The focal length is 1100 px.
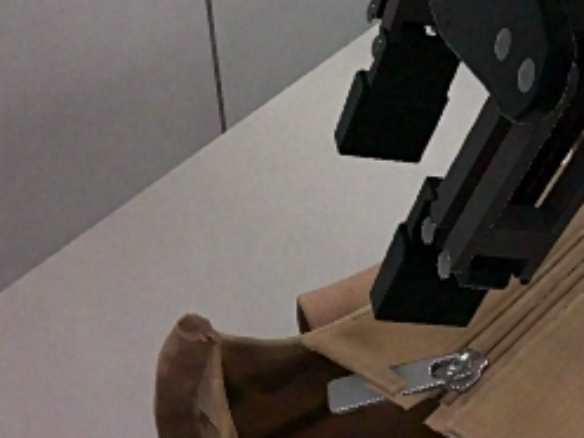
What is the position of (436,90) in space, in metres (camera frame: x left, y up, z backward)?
(-0.031, 0.027, -0.232)

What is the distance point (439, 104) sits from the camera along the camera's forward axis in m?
0.234

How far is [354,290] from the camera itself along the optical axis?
11.85 inches

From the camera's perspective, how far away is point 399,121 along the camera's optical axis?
237 mm

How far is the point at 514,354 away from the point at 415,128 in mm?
65

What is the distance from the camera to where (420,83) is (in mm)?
230

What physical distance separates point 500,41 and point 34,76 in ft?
1.313

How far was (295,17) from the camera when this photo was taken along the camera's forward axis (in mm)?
652

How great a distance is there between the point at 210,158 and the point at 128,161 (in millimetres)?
45

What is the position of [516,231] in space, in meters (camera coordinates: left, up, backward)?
(-0.036, -0.002, -0.176)

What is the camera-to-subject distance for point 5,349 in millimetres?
525

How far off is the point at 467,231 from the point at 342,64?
0.493 meters

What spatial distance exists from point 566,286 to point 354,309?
57 mm

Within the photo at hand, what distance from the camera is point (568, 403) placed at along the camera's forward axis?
25.3cm

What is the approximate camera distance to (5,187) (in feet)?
1.816

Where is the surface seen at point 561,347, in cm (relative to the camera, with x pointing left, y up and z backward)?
(-6.5, -3.1, -26.5)

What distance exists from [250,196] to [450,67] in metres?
0.365

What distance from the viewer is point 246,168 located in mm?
603
